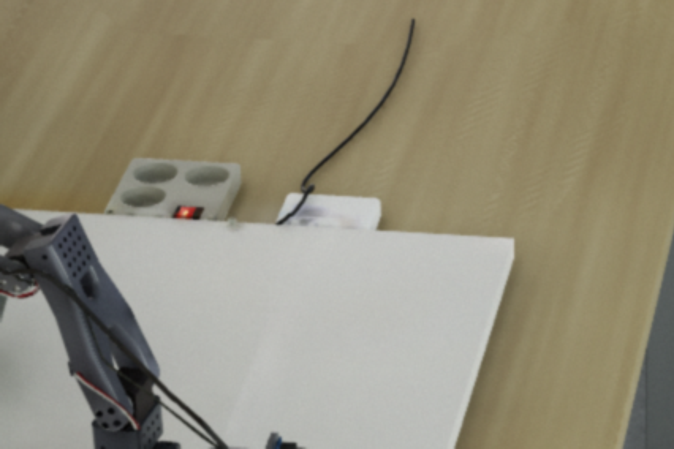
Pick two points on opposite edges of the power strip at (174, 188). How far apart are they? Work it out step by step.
Real size ≈ 10.0 cm
Edges: (118, 186), (236, 192)
Size in pixels = √((236 - 118)² + (192 - 186)²) = 118 px
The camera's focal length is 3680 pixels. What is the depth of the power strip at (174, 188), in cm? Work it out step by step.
Distance from the camera = focal length · real size / size in pixels = 3680 · 10.0 / 118 = 311.9 cm
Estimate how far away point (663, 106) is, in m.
3.28
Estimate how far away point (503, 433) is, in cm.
278.0
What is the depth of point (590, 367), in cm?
286.8
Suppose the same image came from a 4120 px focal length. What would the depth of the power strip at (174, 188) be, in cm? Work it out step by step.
Distance from the camera = focal length · real size / size in pixels = 4120 · 10.0 / 118 = 349.2 cm
